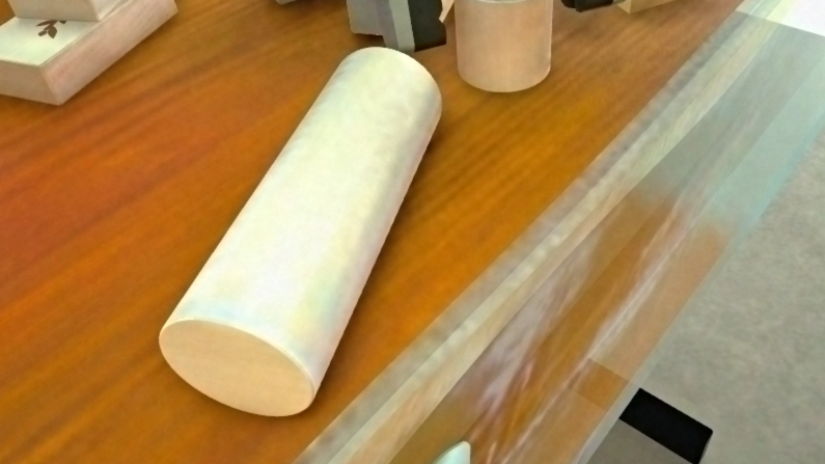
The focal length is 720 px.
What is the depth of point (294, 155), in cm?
15.3
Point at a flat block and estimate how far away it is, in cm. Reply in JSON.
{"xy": [24, 50], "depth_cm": 21.8}
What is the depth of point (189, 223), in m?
0.18
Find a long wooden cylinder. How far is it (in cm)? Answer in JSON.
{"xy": [278, 252], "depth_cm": 13.2}
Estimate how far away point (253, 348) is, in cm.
12.4
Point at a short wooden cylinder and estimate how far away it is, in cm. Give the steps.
Location: (495, 10)
Edges: (455, 24), (552, 24)
Apparent span = 552 - 455 = 97 px
Real span ~ 2.8 cm
Depth = focal length * real span / apparent span = 720 * 2.8 / 97 = 20.8 cm
